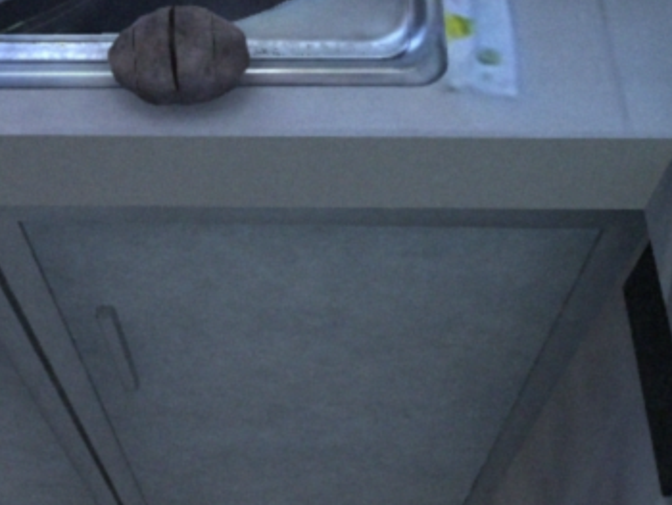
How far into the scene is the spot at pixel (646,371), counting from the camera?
45.3 centimetres
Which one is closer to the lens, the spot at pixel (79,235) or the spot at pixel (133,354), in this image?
the spot at pixel (79,235)
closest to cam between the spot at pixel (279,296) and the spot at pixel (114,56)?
the spot at pixel (114,56)
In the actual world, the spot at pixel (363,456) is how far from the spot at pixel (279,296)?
24.7 centimetres
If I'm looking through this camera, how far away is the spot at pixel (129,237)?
44.3 centimetres
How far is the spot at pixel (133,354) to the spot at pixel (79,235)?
13.0 centimetres
